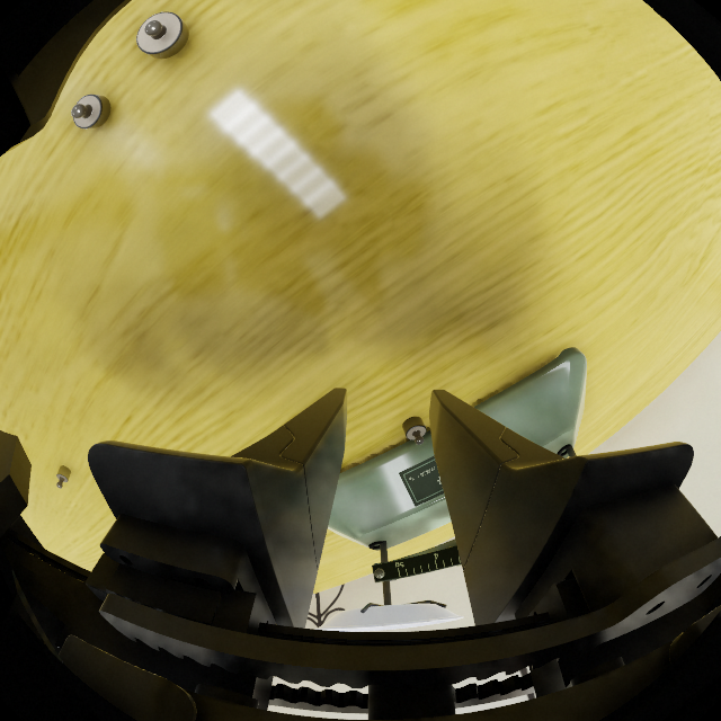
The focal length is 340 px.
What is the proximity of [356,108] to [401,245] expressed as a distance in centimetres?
5.1

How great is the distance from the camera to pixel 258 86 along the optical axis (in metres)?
0.076

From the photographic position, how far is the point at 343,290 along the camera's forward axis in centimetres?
12.4

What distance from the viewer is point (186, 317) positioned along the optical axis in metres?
0.116

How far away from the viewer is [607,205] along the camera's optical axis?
12.0cm

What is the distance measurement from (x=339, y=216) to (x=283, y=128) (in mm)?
35

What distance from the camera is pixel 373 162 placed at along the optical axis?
0.098 m

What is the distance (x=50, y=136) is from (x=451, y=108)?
138 millimetres

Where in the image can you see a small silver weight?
[89,116]

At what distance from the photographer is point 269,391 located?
0.477 ft

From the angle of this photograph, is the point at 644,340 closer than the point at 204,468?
No

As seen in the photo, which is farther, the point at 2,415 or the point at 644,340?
the point at 644,340

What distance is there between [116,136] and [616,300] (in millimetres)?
245

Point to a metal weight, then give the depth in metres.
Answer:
(174, 36), 0.053 metres

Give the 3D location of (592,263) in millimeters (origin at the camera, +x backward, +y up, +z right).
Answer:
(-138, 49, 116)

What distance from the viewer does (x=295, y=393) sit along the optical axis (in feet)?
0.489

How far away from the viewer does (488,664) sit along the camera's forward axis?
0.080 ft

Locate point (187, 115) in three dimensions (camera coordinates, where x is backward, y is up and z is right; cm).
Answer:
(-7.6, 7.5, -5.3)

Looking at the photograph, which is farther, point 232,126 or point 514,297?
point 514,297
